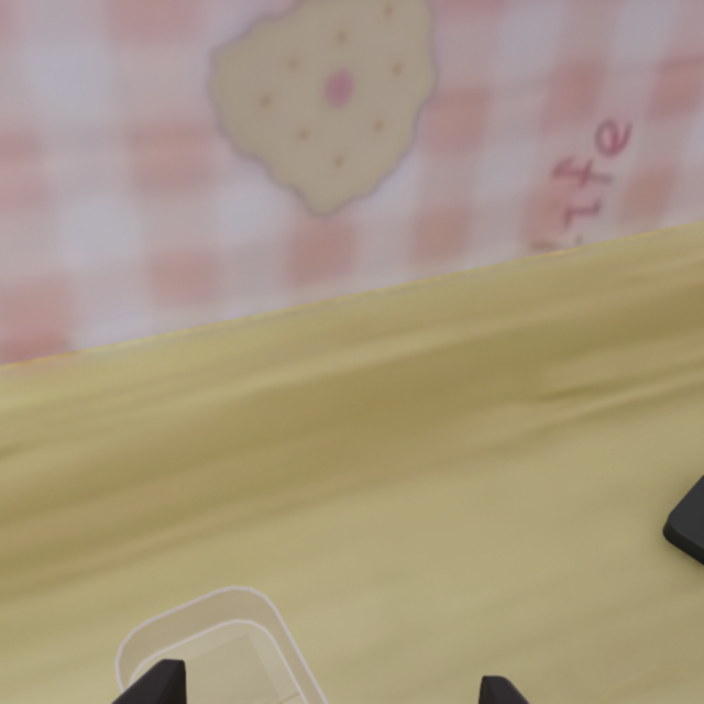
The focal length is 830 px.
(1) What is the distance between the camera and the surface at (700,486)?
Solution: roughly 232 millimetres
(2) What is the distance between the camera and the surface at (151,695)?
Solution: roughly 90 millimetres
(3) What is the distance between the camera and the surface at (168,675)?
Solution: roughly 96 millimetres
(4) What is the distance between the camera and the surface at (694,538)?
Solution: roughly 218 millimetres
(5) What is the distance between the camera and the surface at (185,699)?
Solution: roughly 104 millimetres
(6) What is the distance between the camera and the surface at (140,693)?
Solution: roughly 91 millimetres
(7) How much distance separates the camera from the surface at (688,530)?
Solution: roughly 220 millimetres
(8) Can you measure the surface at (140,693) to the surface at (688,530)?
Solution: roughly 172 millimetres
